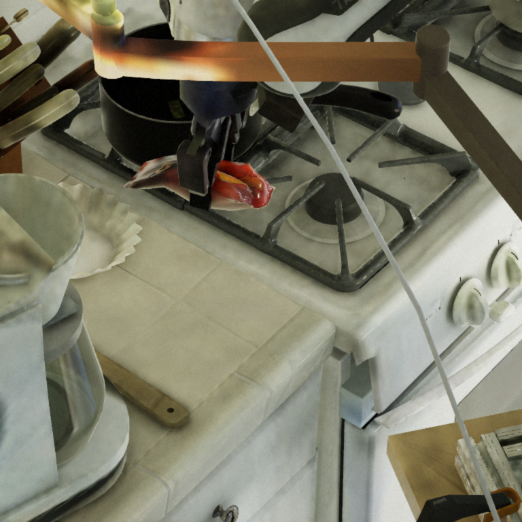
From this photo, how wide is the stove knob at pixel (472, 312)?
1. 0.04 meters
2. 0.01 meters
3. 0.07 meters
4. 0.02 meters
1
